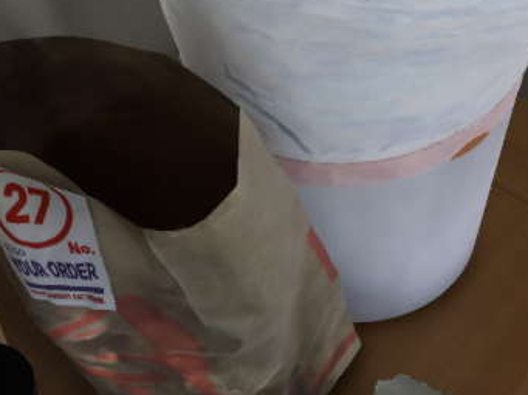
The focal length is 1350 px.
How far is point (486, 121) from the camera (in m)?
0.737
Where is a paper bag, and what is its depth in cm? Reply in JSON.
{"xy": [133, 230], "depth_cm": 59.7}
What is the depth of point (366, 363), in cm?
83.8
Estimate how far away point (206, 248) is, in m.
0.596
